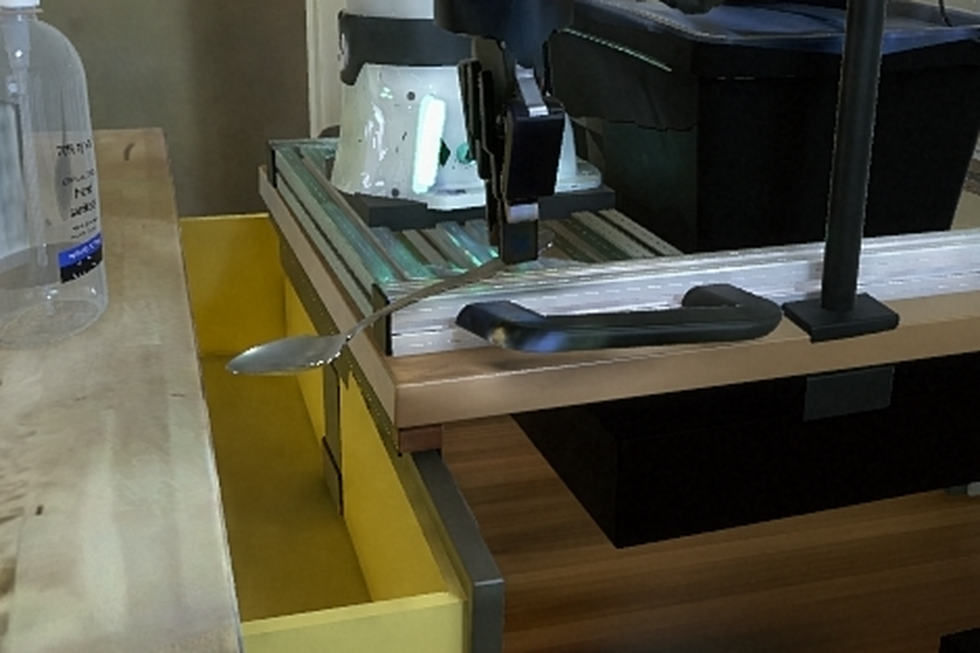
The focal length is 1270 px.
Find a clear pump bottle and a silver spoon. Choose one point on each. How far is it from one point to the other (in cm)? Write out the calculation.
Clear pump bottle: at (5, 103), depth: about 76.0 cm
Silver spoon: at (251, 361), depth: about 70.1 cm
Difference in the image plane: about 22.2 cm
Depth difference = 76.0 - 70.1 = 5.9 cm
Straight-line distance = sqrt(difference in the image plane^2 + depth difference^2) = sqrt(22.2^2 + 5.9^2) = 23.0 cm
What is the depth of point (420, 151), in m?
0.982
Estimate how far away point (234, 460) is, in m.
1.166
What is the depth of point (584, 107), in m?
1.140
